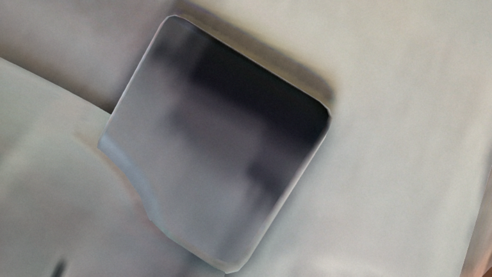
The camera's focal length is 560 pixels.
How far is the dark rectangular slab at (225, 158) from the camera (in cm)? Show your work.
Actual span ≈ 6.1 cm
Endpoints: (121, 95), (288, 196)
Span in pixels = √((288 − 121)² + (196 − 95)²) = 195 px
Depth = focal length × actual span / span in pixels = 560 × 6.1 / 195 = 17.5 cm
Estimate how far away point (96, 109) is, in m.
0.18
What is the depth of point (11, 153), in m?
0.16
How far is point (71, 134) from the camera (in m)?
0.17
